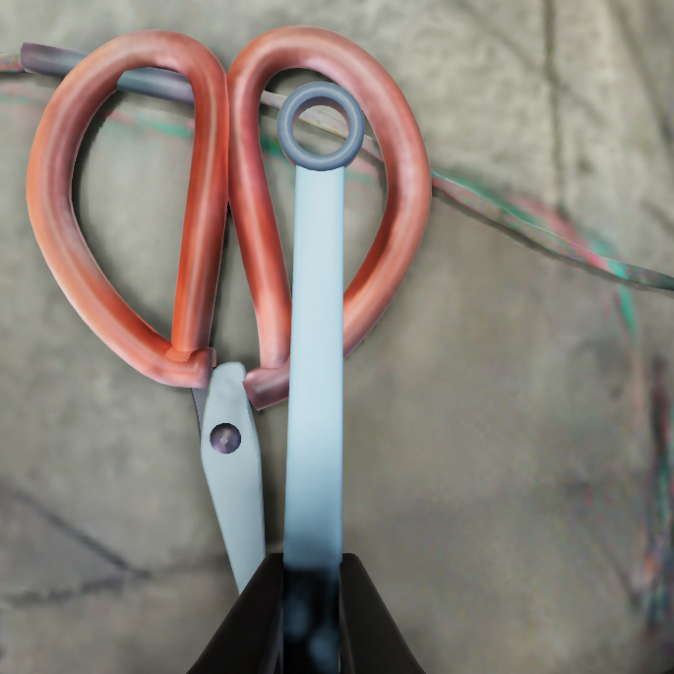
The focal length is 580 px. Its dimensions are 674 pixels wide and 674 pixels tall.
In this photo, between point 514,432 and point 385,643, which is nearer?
point 385,643

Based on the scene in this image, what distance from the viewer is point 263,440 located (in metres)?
0.183

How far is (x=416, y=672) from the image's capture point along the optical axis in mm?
65

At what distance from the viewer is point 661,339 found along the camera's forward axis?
0.185 metres

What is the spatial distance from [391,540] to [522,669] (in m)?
0.063

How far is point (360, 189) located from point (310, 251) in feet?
0.304

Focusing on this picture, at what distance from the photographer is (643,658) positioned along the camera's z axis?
0.194 metres

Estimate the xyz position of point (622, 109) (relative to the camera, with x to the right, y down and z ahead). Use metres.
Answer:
(0.088, -0.070, 0.180)

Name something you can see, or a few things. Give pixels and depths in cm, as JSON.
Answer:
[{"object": "light blue combination wrench", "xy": [318, 466], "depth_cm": 9.3}, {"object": "red handled scissors", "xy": [230, 390], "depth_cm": 16.9}]

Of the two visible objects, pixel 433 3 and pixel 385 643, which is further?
pixel 433 3

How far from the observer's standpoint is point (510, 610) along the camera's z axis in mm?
190

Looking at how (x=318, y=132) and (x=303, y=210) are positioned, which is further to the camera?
(x=318, y=132)

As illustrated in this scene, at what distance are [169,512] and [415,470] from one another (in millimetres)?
80

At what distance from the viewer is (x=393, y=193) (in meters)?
0.164

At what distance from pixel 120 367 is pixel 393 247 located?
0.091 m

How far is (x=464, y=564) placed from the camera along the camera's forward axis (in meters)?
0.188

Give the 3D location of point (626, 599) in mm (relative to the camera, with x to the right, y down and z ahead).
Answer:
(96, 87, 192)

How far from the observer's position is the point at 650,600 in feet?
0.630
